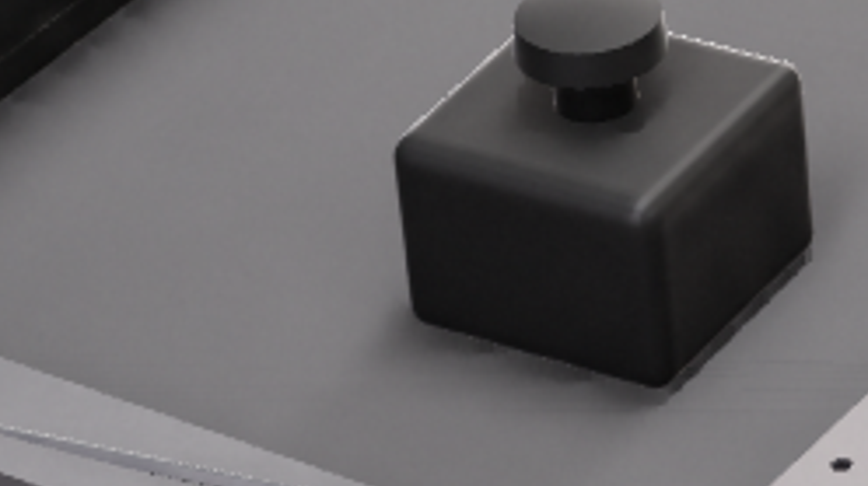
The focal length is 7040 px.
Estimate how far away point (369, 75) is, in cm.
194.6
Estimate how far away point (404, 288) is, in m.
1.85
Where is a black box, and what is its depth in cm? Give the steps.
Pixel: (593, 197)
Endpoints: (472, 338), (732, 48)
Apparent size = √((732 − 472)² + (338 − 48)²) = 389 px
Actual size ≈ 10.1 cm
Depth = focal length × actual size / apparent size = 7040 × 10.1 / 389 = 182.8 cm
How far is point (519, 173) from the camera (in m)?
1.79
